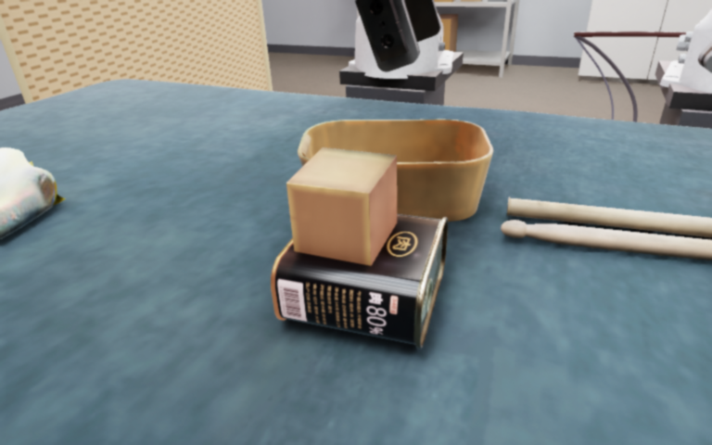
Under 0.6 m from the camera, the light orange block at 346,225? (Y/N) Y.
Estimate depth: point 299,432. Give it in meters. 0.237
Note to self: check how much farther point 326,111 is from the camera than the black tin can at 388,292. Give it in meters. 0.432
